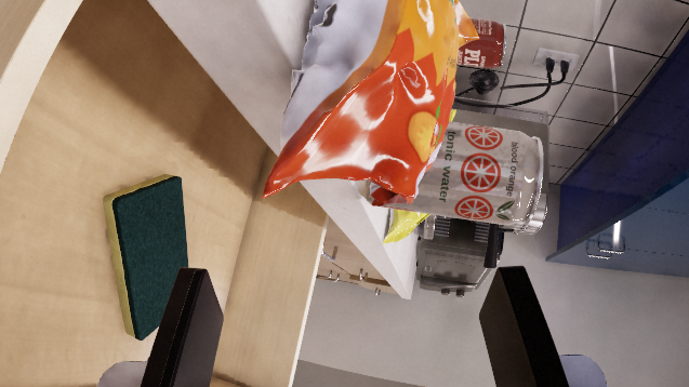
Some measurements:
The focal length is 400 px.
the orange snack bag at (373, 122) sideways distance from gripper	right 0.2 in
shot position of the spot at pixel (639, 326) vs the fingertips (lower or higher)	lower
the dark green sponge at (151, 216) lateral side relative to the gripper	left
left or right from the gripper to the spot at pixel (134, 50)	left
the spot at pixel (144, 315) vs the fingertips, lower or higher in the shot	lower
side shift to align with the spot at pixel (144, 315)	left 5.7 in
